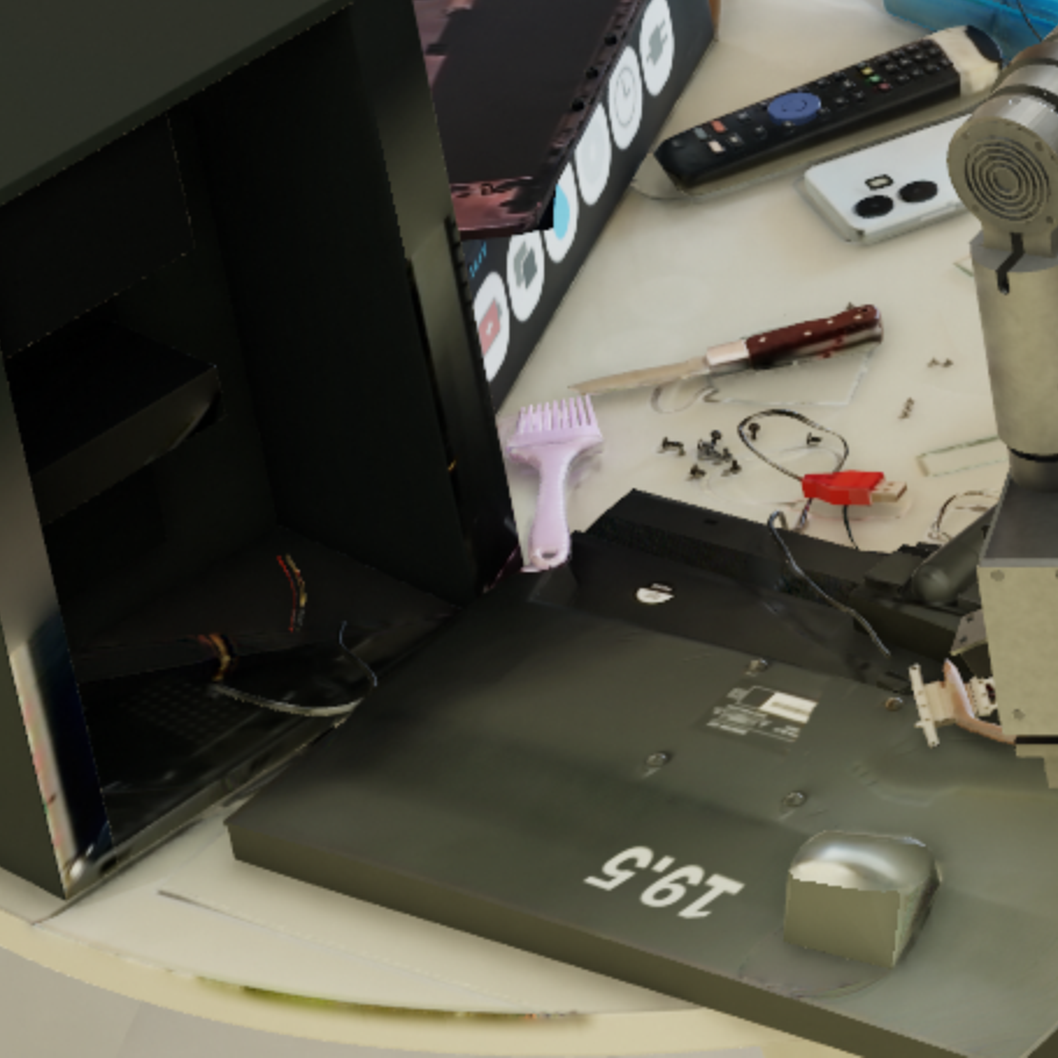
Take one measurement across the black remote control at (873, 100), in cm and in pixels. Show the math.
True size ≈ 18.7 cm
Endpoints: (669, 179), (1001, 51)
Size in pixels = √((1001 - 669)² + (179 - 51)²) = 356 px
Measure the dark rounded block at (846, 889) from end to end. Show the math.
True size ≈ 6.1 cm
Endpoints: (788, 875), (925, 909)
Size in pixels = √((925 - 788)² + (909 - 875)²) = 141 px
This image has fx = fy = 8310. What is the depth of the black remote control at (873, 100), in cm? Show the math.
Depth = focal length · true size / size in pixels = 8310 · 18.7 / 356 = 436.5 cm
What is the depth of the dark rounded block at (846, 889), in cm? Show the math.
Depth = focal length · true size / size in pixels = 8310 · 6.1 / 141 = 359.5 cm
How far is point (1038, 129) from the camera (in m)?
3.319
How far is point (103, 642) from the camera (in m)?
3.867
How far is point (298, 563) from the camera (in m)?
3.903
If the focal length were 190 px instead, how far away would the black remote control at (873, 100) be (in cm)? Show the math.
Depth = focal length · true size / size in pixels = 190 · 18.7 / 356 = 10.0 cm
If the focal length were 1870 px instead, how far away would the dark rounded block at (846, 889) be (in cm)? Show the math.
Depth = focal length · true size / size in pixels = 1870 · 6.1 / 141 = 80.9 cm
